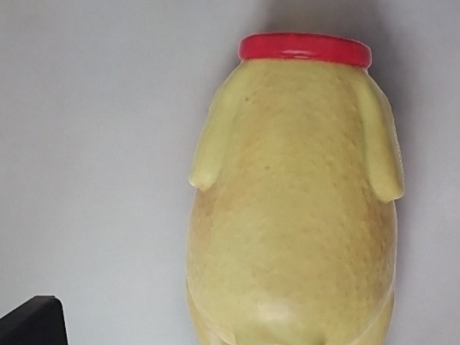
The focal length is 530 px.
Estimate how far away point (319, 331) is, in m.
0.181
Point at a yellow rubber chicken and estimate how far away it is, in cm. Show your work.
Pixel: (292, 200)
Edge pixels: (187, 234), (396, 242)
Apparent span = √((396 − 187)² + (242 − 234)²) = 209 px
True span ≈ 7.8 cm
Distance from the camera = focal length × true span ÷ apparent span = 530 × 7.8 ÷ 209 = 19.8 cm
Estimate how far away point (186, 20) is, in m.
0.234
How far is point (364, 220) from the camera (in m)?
0.185
